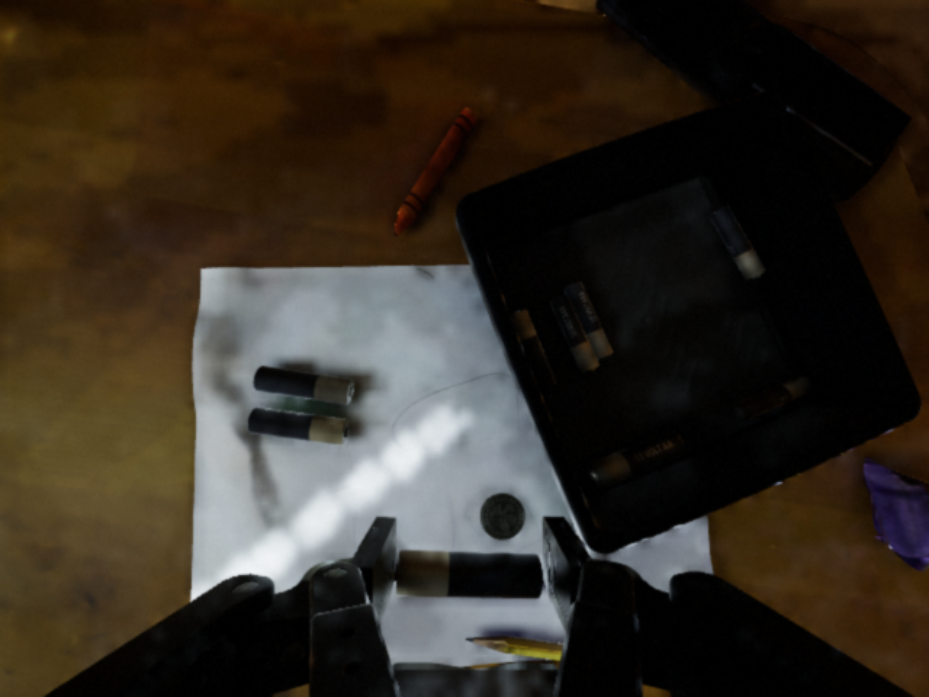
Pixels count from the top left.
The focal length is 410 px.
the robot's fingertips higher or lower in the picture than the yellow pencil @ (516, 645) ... higher
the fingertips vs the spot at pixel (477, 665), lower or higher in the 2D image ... higher
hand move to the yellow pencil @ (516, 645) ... right by 1.0 inches, then down by 3.3 inches, then forward by 2.7 inches
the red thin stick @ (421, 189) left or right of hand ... left
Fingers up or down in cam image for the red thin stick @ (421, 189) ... up
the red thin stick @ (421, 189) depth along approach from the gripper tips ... 3.3 inches
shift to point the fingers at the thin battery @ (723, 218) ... right by 5.6 inches, then up by 5.6 inches
